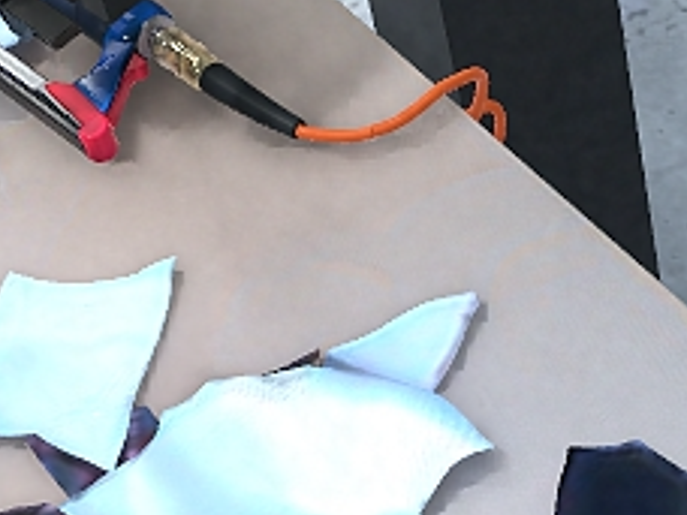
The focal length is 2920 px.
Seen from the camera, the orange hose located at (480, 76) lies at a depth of six feet.
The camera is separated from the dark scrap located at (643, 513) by five feet.
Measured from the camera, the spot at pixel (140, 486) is five feet away.
